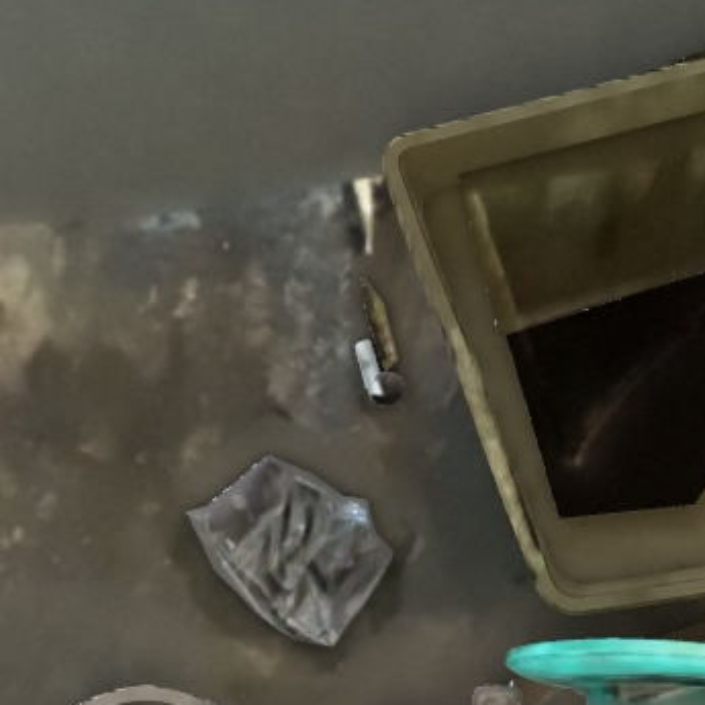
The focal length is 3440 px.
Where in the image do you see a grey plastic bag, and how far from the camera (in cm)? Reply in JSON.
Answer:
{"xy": [280, 571], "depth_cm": 448.5}

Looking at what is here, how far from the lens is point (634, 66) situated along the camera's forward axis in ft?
15.227

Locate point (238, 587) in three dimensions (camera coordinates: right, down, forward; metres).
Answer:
(-0.150, 0.308, 4.491)

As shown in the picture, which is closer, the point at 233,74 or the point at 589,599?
the point at 589,599

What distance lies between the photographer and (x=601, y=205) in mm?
4570

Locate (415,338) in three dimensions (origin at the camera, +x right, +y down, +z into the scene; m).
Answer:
(0.084, -0.019, 4.572)

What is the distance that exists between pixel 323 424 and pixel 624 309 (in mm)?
425

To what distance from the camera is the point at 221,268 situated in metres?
4.587

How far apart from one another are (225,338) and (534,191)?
454mm

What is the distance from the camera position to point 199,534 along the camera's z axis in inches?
177.35

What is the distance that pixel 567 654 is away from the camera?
13.539 feet

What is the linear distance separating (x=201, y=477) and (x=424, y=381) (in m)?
0.322

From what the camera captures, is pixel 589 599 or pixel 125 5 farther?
pixel 125 5

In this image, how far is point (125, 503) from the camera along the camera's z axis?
4529 mm

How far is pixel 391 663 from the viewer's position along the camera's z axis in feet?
14.741

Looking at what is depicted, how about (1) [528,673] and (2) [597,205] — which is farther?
(2) [597,205]

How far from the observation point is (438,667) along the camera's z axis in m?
4.492

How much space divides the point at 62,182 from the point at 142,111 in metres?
0.145
